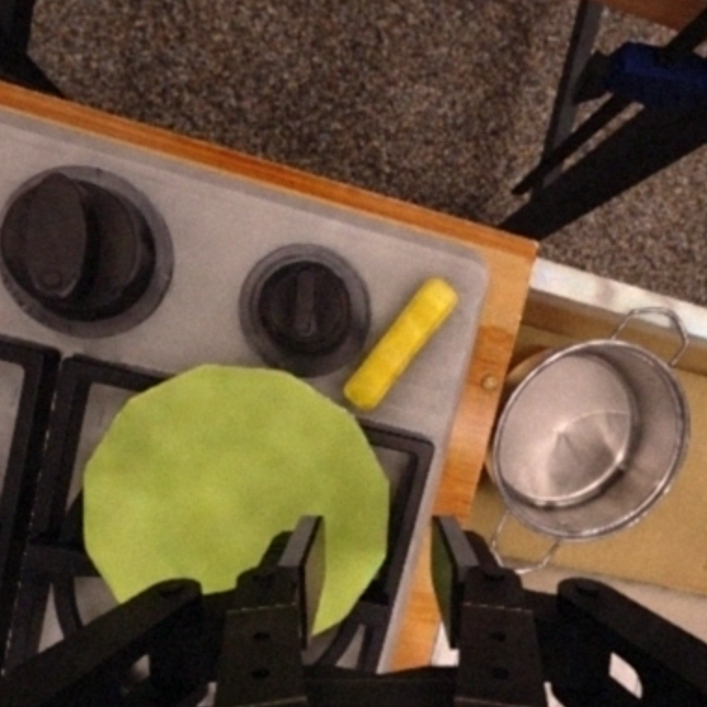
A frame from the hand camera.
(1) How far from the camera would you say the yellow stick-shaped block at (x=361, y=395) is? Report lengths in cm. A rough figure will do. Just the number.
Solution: 18
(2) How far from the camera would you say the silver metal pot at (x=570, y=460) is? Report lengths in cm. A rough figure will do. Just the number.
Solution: 25
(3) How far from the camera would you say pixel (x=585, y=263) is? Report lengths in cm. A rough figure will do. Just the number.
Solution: 77
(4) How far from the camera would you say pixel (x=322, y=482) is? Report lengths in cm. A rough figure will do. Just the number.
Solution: 16
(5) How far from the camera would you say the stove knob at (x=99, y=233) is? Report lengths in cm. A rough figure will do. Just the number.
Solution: 18
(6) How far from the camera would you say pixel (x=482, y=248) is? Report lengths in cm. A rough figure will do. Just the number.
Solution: 21
